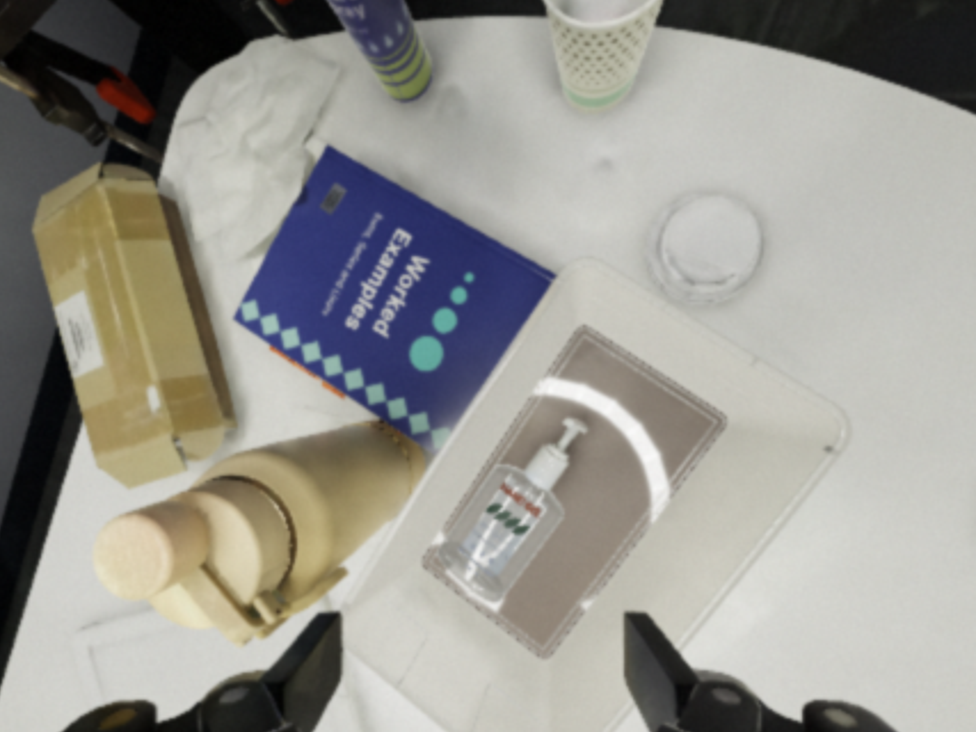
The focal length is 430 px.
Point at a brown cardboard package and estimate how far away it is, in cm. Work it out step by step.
Location: (120, 374)
Edge pixels: (91, 167), (175, 475)
Size in the image = sqrt((175 - 91)**2 + (475 - 167)**2) = 319 px
Real size ~ 30.5 cm
Distance from the camera = focal length * real size / size in the image = 430 * 30.5 / 319 = 41.1 cm
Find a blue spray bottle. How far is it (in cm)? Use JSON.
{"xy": [382, 19], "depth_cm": 31.9}
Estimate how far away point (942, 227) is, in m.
0.33
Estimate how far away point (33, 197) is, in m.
1.12
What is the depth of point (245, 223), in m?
0.43
